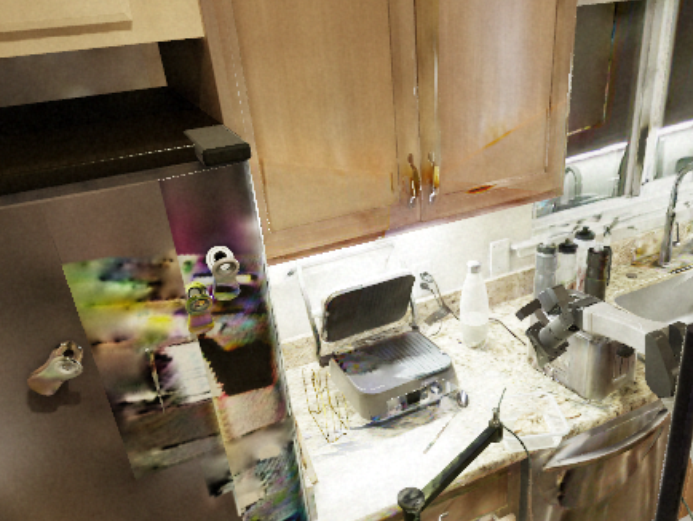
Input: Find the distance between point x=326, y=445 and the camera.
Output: 1.46 m from the camera.
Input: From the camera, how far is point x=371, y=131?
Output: That's 1.31 m.
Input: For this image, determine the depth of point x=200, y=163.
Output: Close to 0.77 m.
